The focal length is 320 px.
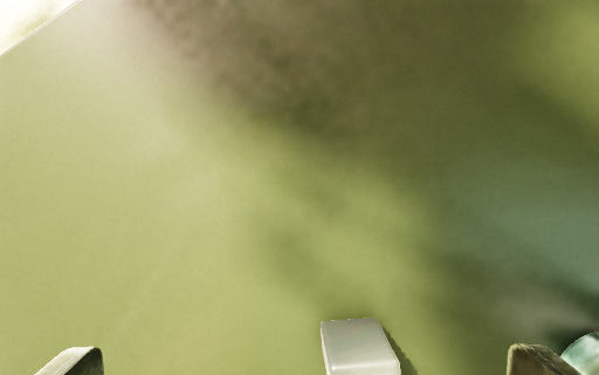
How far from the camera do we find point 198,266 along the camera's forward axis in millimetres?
201

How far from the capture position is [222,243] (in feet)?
0.65

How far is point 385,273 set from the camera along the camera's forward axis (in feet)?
0.68

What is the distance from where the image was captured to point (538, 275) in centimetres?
21.4

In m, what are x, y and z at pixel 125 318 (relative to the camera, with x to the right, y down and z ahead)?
(-0.111, 0.084, 0.205)

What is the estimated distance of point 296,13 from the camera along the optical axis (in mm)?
175

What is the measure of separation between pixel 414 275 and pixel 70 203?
21.7 cm

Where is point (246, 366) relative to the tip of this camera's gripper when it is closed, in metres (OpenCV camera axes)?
(-0.037, 0.080, 0.136)

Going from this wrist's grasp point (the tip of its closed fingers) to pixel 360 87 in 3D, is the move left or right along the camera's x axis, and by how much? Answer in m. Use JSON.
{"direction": "right", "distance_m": 0.034}

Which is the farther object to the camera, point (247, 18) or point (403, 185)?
point (403, 185)

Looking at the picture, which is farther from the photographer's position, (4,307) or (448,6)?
(4,307)

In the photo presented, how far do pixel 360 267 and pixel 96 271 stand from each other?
165mm

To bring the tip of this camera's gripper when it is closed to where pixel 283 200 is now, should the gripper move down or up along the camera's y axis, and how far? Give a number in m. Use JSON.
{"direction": "up", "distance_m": 0.033}

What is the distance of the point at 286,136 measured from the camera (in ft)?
0.62

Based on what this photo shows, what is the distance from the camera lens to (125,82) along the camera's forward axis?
17.8cm

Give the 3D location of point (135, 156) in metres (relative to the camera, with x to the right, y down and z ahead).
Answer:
(-0.095, -0.018, 0.186)

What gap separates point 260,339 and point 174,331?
0.183ft

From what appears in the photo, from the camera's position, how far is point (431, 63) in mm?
184

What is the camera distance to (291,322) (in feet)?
0.69

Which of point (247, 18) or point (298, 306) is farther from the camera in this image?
point (298, 306)

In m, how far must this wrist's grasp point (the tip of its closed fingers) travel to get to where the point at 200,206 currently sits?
0.13

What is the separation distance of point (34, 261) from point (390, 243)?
219 mm

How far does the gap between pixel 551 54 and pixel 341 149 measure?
13.3cm

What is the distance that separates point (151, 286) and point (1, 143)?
11.6cm

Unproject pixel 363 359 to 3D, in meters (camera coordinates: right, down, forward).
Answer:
(0.035, 0.093, 0.175)
